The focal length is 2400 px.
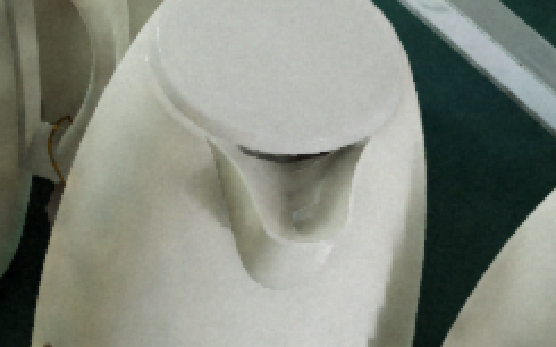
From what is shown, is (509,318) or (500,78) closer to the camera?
(509,318)

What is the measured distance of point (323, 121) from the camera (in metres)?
0.78

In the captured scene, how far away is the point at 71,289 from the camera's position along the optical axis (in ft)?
2.77

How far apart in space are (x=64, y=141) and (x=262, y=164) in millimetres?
156

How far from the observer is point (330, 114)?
0.78 meters

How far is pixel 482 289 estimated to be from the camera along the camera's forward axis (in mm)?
814

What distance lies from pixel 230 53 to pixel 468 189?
291mm

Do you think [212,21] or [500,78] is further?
[500,78]

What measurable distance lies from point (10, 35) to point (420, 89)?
0.27 metres

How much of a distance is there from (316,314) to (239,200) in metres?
0.06

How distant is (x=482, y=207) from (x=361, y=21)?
0.26 metres

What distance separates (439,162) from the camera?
1.07 m

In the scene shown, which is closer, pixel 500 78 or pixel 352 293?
pixel 352 293

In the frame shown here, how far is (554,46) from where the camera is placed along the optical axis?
3.699ft

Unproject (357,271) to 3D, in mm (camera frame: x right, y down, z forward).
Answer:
(27, 33, 809)

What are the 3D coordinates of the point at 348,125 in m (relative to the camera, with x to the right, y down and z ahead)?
(0.023, -0.015, 0.777)

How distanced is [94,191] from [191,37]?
2.64 inches

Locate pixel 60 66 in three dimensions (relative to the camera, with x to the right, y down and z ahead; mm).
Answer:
(-89, -44, 982)

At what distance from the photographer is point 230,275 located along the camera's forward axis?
79.6 cm

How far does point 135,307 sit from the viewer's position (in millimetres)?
819

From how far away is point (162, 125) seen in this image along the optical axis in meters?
0.78
